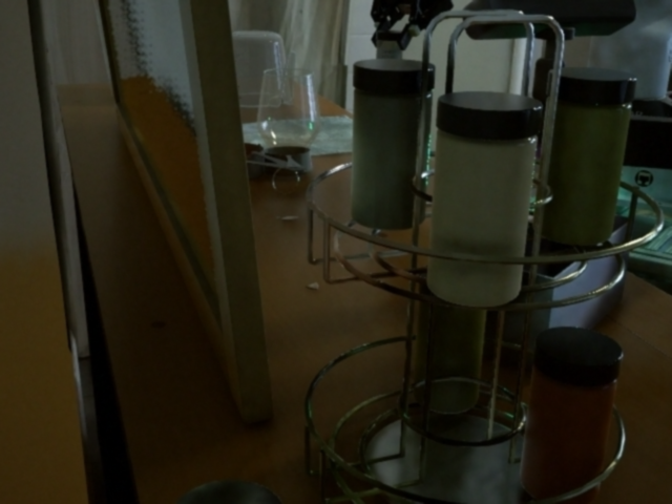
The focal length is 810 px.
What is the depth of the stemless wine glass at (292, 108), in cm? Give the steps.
Actual span ≈ 8.3 cm
Endpoints: (258, 108), (318, 108)
Span in the image = 318 - 258 = 60 px
Distance from the camera = focal length × actual span / span in the image = 810 × 8.3 / 60 = 112.1 cm
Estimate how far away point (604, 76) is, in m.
0.411
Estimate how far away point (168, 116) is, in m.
0.668
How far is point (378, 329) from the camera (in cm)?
64.9
